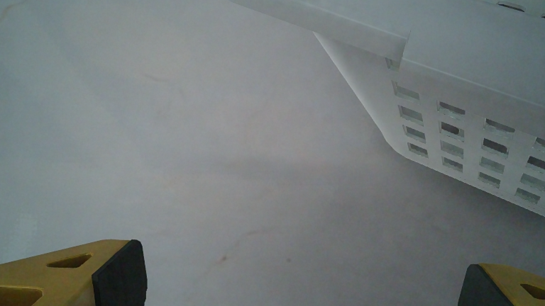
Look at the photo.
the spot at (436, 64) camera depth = 7.4 centimetres
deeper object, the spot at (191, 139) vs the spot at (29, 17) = the spot at (29, 17)
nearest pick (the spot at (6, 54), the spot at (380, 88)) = the spot at (380, 88)
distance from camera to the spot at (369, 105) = 14.7 centimetres
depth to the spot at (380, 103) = 14.1 centimetres
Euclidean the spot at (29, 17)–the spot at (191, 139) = 11.5 centimetres
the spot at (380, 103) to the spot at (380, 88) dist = 1.0 centimetres
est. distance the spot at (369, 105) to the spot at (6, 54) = 18.0 centimetres
